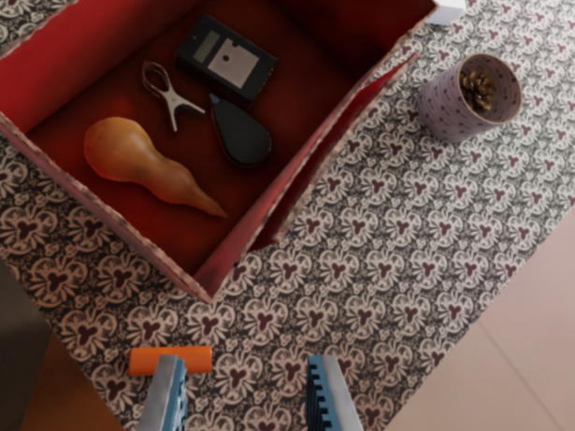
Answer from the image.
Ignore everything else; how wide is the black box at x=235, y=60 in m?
Around 0.058 m, I'd say.
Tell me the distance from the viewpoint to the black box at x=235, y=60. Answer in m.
It's roughly 0.363 m from the lens.
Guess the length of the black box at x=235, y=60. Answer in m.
That's around 0.084 m.
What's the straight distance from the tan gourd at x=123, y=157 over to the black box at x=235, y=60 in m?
roughly 0.144 m
